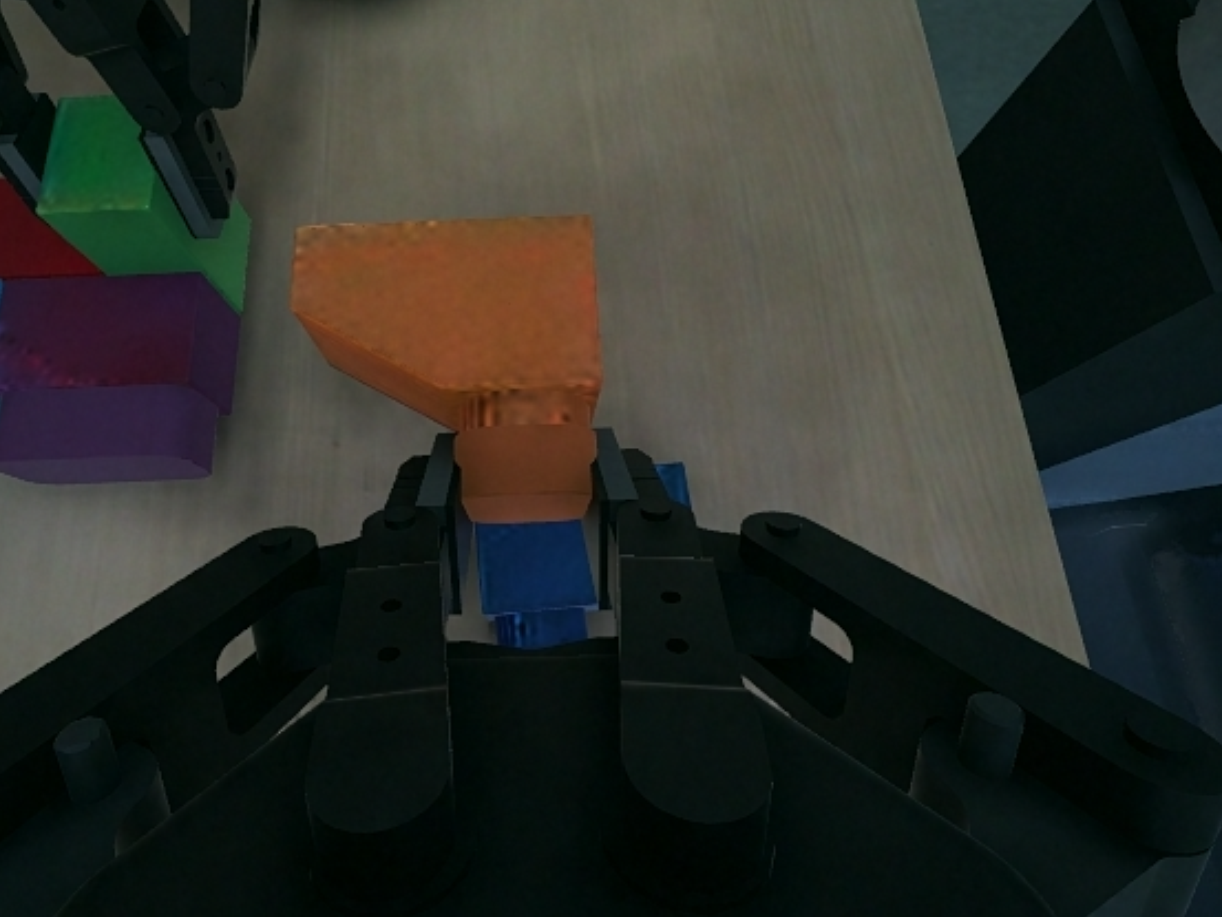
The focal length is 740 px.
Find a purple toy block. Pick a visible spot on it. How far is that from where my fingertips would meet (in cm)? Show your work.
Where the fingertips would meet: pixel (526, 485), depth ≈ 15.6 cm
Purple toy block: pixel (69, 403), depth ≈ 21.2 cm
Ahead = object depth − fingertip depth = 21.2 − 15.6 = 5.6 cm
Right of the fingertips ≈ -13.1 cm
Down from the fingertips ≈ -1.8 cm
Straight-line distance = √(ahead² + right² + down²) = √(5.6² + (-13.1)² + (-1.8)²) = 14.4 cm
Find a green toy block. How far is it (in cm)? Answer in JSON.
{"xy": [107, 155], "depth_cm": 19.9}
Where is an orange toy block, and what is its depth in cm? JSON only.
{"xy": [480, 301], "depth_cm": 14.4}
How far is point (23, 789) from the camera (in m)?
0.074
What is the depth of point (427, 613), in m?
0.086
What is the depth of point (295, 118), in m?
0.297
